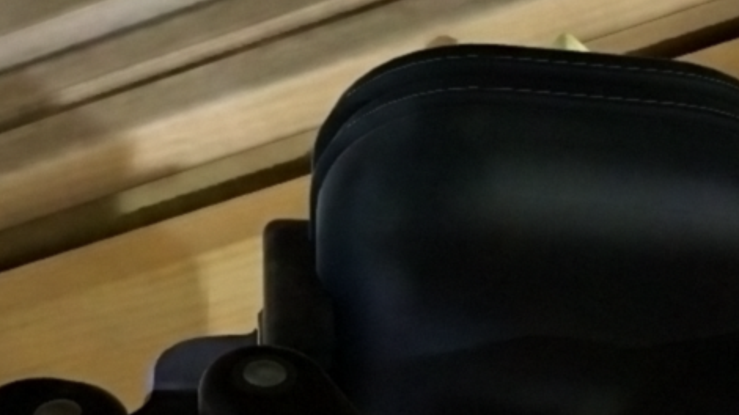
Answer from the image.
Measured from the camera, the closer of the spot at [33, 99] and the spot at [582, 315] is the spot at [582, 315].
Measured from the camera, the closer of the spot at [532, 44] and the spot at [437, 264] is the spot at [437, 264].
The camera is separated from the spot at [403, 301] by 14.0 centimeters.
The spot at [524, 129] has a depth from the camera of 13.4 centimeters.
A string stretched from the spot at [532, 44] to the spot at [582, 315] would measure 20.5 centimeters.
In this image, the depth of the spot at [496, 258] is roughly 13.5 centimeters.
Measured point to point, the spot at [33, 99] and the spot at [437, 264] are 25.7 centimeters apart.
